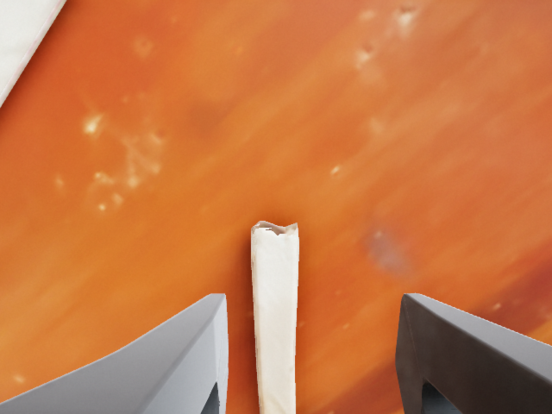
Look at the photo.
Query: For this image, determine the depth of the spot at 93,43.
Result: 9.5 cm.
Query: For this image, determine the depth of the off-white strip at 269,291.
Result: 10.8 cm.
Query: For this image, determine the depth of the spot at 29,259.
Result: 11.1 cm.
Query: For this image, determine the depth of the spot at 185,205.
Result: 10.7 cm.
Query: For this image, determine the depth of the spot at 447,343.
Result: 6.2 cm.
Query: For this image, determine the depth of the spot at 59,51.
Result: 9.6 cm.
